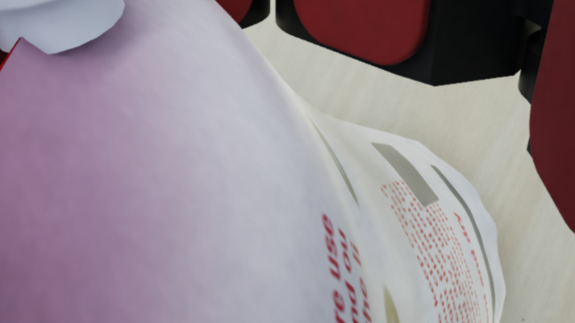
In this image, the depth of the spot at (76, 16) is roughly 0.08m.
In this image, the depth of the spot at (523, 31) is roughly 0.12m.
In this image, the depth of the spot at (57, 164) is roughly 0.08m.
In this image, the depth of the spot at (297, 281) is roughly 0.09m.
